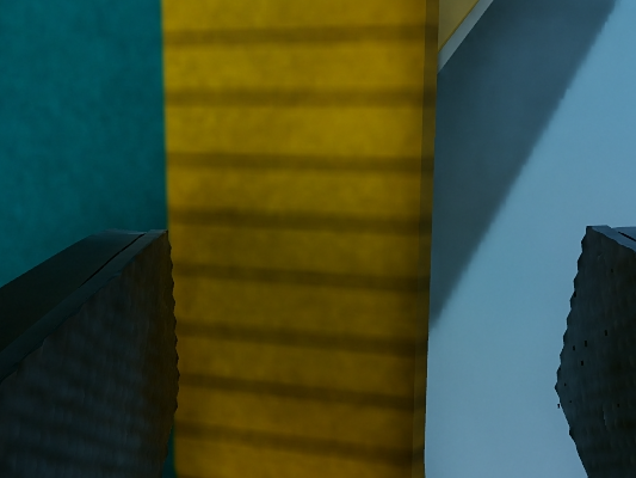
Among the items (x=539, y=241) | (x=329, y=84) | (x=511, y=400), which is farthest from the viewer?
(x=539, y=241)

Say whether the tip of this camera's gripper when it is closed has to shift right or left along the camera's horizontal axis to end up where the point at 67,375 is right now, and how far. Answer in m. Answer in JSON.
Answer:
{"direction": "left", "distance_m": 0.022}

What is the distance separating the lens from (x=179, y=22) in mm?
89

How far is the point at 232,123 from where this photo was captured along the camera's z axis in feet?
0.29

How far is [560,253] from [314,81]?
89 mm

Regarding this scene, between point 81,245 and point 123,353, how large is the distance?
0.035 feet

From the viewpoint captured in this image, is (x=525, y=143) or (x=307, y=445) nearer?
(x=307, y=445)

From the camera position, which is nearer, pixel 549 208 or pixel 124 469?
pixel 124 469

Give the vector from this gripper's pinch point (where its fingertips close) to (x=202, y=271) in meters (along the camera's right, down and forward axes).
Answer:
(-0.020, -0.003, 0.015)

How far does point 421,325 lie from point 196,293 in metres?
0.03

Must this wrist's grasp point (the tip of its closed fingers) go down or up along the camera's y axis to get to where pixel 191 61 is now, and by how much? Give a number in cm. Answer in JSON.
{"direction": "up", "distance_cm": 2.8}

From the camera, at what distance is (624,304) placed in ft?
0.22

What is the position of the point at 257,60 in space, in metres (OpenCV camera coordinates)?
(-0.007, -0.020, 0.087)

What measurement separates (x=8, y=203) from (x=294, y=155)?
0.130 ft

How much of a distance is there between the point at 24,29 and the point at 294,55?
0.116 feet

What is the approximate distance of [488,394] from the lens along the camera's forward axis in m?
0.13

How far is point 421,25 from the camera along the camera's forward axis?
8.2 cm

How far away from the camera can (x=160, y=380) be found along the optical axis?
0.239 ft

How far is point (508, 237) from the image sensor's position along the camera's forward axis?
0.511 feet

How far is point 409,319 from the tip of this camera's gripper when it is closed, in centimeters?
1.0

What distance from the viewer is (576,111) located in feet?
0.60

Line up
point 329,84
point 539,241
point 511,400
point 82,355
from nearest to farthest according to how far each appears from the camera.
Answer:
1. point 82,355
2. point 329,84
3. point 511,400
4. point 539,241

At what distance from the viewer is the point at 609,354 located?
0.07 m

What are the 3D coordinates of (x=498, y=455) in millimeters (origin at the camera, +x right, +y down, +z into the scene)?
(30, 37, 128)

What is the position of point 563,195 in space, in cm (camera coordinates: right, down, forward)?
(5.3, -0.9, 16.5)

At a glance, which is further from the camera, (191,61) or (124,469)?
(191,61)

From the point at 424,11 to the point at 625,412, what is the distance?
45mm
